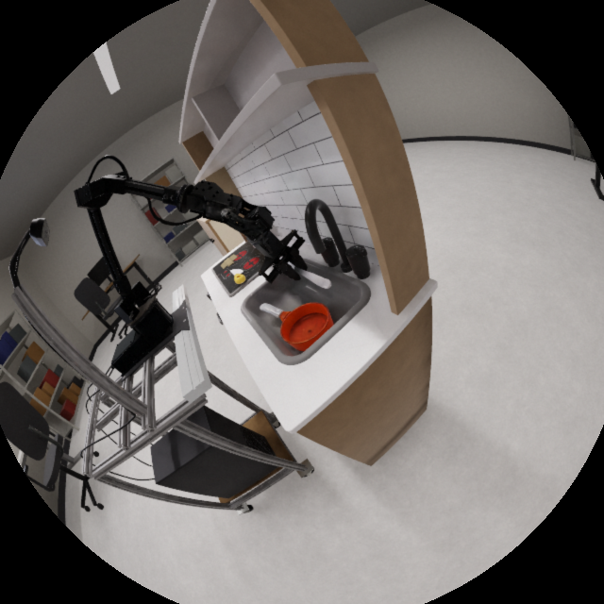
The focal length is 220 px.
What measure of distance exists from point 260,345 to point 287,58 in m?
0.425

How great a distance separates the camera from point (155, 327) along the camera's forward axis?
16.56 inches

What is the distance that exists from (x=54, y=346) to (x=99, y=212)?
0.849 feet

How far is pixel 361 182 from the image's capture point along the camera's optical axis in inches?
6.70

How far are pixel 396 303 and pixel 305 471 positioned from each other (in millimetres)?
681

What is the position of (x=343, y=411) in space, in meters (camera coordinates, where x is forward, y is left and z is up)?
(0.295, -0.061, -0.158)

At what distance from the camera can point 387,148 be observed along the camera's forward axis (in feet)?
0.556

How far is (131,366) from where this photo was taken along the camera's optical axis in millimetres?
406

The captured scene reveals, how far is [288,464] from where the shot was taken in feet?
1.755

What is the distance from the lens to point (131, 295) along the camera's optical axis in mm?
399

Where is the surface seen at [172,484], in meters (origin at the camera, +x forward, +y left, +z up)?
(0.377, 0.338, -0.476)

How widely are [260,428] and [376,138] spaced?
2.758 ft

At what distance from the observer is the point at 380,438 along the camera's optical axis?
1.563 feet

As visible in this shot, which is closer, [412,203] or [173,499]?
[412,203]

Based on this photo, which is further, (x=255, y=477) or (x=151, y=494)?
(x=255, y=477)

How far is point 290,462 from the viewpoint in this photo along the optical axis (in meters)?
0.563

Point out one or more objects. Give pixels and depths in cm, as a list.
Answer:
- tap spout [310, 216]: 27.3 cm
- orange toy pan [310, 328]: 39.2 cm
- tap knob [361, 266]: 33.5 cm

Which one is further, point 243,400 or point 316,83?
point 243,400
